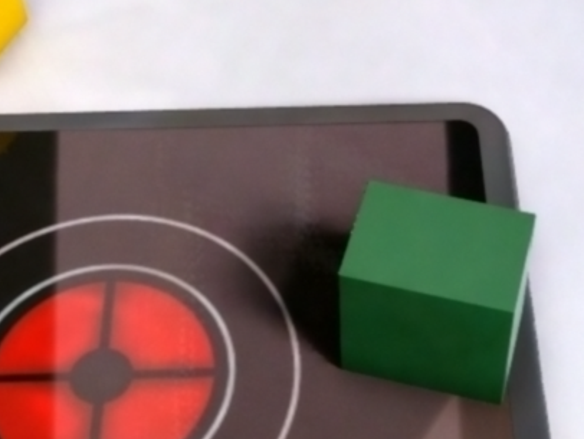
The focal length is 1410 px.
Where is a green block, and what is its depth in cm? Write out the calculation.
Position in the image: (397, 282)
Opposite edges: (339, 271), (521, 310)
Size in pixels = √((521 - 339)² + (310 - 271)²) = 186 px
Actual size ≈ 3.9 cm
Depth = focal length × actual size / size in pixels = 1410 × 3.9 / 186 = 29.6 cm
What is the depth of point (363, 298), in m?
0.298
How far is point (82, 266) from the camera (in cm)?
34.1
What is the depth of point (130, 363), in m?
0.323
